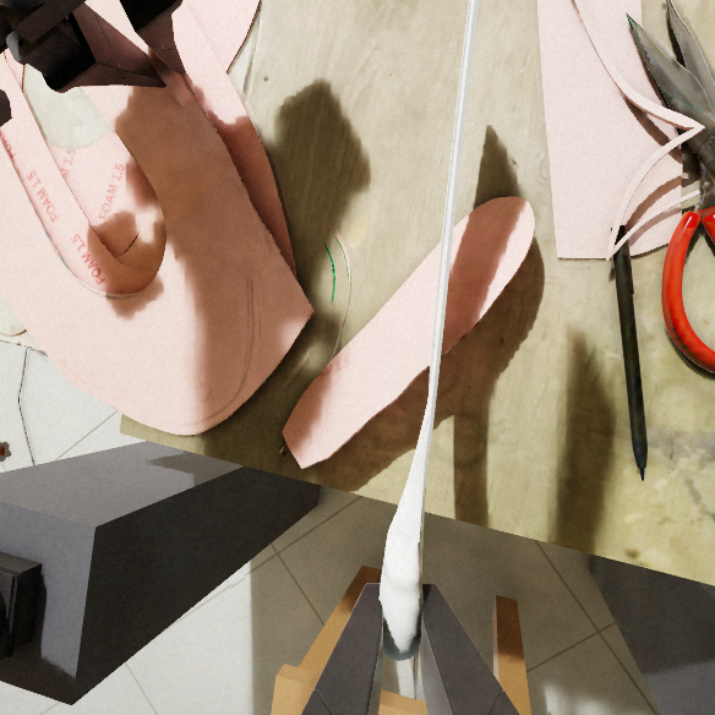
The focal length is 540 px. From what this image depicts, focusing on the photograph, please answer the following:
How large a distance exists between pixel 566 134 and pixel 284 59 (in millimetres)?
184

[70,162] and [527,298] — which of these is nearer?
[527,298]

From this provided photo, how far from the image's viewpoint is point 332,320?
353 millimetres

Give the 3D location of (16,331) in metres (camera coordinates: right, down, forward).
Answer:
(-0.250, -0.015, 0.412)

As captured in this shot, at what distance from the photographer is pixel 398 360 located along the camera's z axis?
1.021ft

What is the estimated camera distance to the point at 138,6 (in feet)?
0.896

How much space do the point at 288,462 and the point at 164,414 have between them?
9.4cm

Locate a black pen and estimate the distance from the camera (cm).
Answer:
(629, 354), 30.1 cm

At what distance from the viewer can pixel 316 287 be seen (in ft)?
1.168

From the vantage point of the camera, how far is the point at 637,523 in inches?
12.02

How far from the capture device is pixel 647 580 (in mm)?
602

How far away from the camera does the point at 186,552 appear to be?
0.532m

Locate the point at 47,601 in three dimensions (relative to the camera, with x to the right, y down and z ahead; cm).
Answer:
(-23.2, 18.8, 40.3)

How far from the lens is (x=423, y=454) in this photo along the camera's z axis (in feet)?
0.394

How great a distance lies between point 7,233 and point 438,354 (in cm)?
40.7

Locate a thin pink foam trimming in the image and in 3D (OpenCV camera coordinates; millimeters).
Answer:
(675, 118), at (168, -123, 288)

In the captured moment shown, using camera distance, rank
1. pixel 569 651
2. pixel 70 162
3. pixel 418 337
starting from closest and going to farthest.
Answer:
pixel 418 337 < pixel 70 162 < pixel 569 651

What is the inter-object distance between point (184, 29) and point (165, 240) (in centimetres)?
13.7

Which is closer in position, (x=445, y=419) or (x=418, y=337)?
(x=418, y=337)
